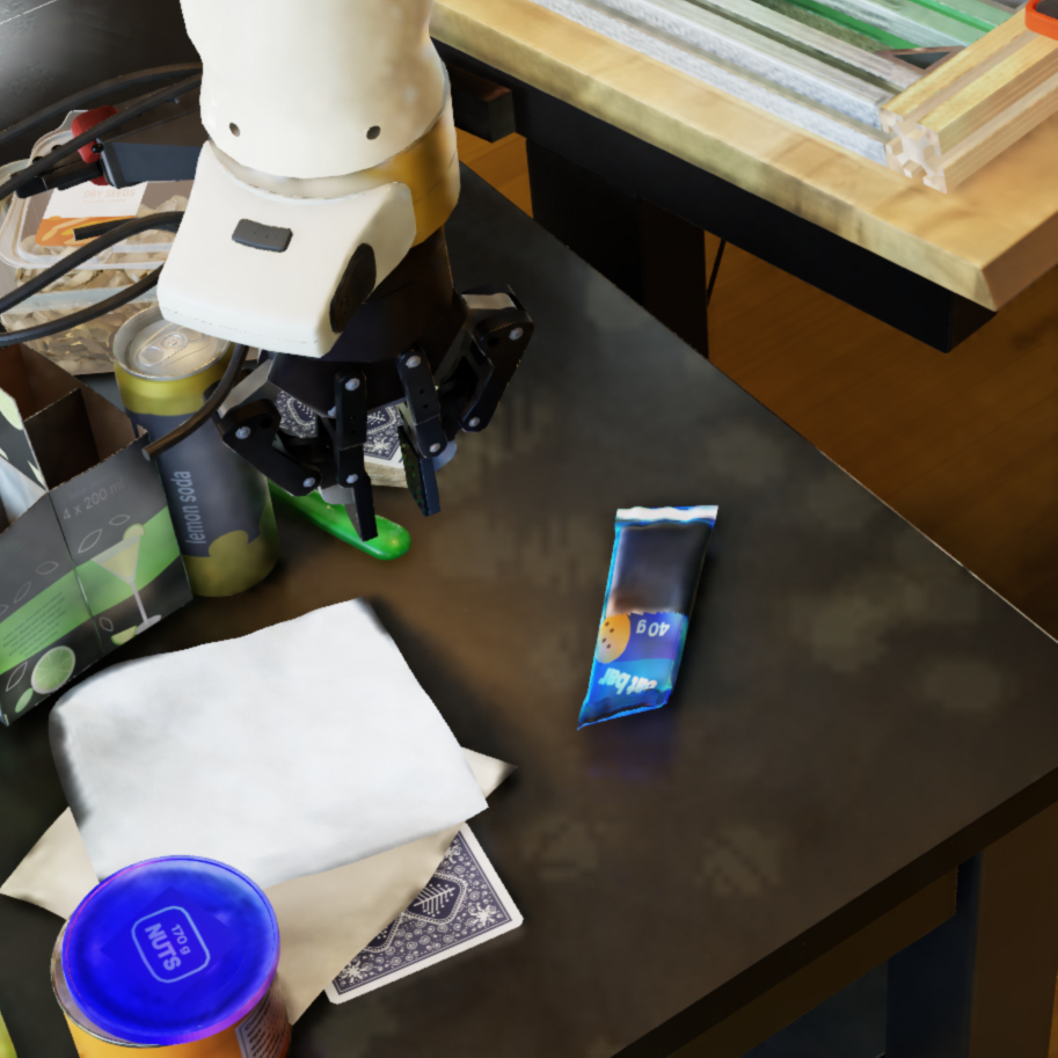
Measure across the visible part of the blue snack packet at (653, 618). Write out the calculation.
Actual size ≈ 4.1 cm
Edges: (602, 609), (688, 625)
Apparent size = √((688 - 602)² + (625 - 609)²) = 87 px
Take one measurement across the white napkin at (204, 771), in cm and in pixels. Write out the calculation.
Actual size ≈ 16.8 cm
Edges: (70, 808), (436, 708)
Apparent size = √((436 - 70)² + (808 - 708)²) = 379 px
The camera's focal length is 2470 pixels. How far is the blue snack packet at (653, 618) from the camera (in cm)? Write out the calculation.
Distance from the camera = focal length · actual size / apparent size = 2470 · 4.1 / 87 = 116.4 cm
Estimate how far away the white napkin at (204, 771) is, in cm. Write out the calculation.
Distance from the camera = focal length · actual size / apparent size = 2470 · 16.8 / 379 = 109.5 cm
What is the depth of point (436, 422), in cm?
100.2
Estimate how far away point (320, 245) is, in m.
0.85
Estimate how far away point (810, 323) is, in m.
2.44
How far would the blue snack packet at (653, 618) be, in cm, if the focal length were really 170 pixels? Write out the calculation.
Distance from the camera = focal length · actual size / apparent size = 170 · 4.1 / 87 = 8.0 cm
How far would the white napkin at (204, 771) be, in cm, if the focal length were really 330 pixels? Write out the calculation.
Distance from the camera = focal length · actual size / apparent size = 330 · 16.8 / 379 = 14.6 cm
